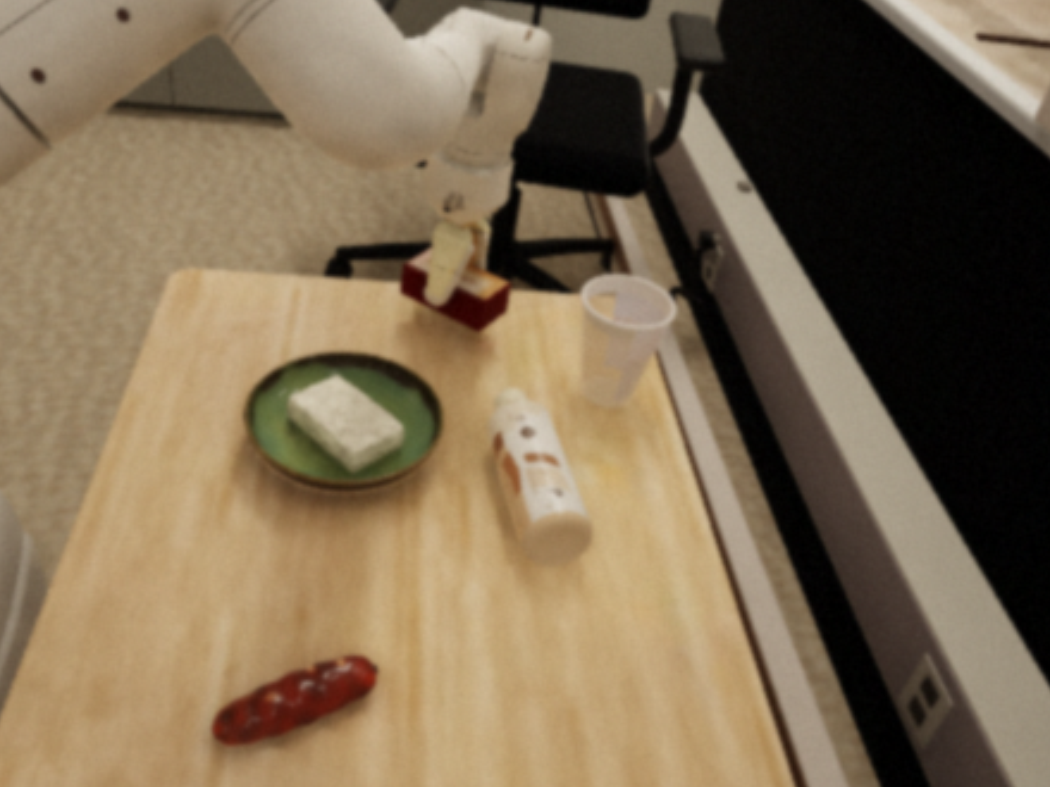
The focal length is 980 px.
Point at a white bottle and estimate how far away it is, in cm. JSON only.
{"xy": [547, 535], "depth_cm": 88.4}
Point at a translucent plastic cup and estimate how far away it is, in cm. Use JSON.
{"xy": [633, 337], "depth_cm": 103.3}
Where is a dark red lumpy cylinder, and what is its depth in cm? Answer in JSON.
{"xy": [301, 697], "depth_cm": 74.6}
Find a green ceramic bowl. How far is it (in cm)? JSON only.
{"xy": [378, 380], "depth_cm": 106.9}
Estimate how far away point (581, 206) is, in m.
2.49
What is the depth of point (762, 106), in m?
2.16
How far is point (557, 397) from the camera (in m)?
1.12
